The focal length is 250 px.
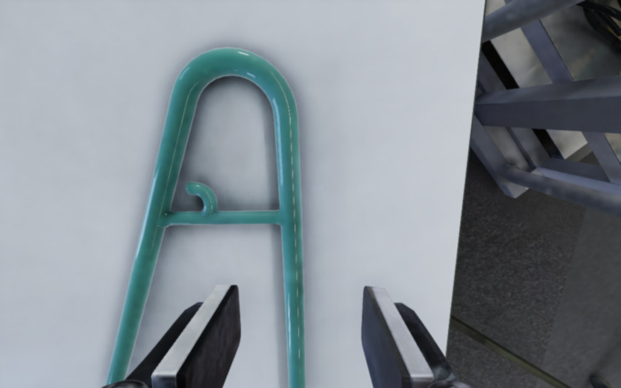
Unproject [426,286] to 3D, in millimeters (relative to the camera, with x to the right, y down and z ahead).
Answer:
(56, 45, 123)

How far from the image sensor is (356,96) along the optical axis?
0.098m

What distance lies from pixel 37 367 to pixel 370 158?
20.3cm

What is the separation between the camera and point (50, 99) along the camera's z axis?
0.318 ft

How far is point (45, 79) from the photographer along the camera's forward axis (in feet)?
0.312

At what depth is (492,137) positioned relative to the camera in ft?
2.500

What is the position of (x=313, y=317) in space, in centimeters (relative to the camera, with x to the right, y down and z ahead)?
(0.2, 6.2, 12.7)

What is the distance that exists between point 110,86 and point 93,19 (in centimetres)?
2.2

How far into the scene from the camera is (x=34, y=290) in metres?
0.121

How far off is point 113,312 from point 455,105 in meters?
0.182

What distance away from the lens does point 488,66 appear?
2.264ft

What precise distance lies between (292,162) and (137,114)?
0.208ft

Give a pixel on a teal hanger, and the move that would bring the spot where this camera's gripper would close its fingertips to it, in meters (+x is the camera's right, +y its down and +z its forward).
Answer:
(168, 176), offset (-0.051, -0.046, 0.010)

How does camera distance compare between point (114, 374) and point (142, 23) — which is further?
point (114, 374)

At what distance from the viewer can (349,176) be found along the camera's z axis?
107mm

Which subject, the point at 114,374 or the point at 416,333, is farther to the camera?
the point at 114,374

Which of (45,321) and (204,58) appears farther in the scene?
(45,321)

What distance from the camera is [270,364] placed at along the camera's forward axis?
0.446 feet
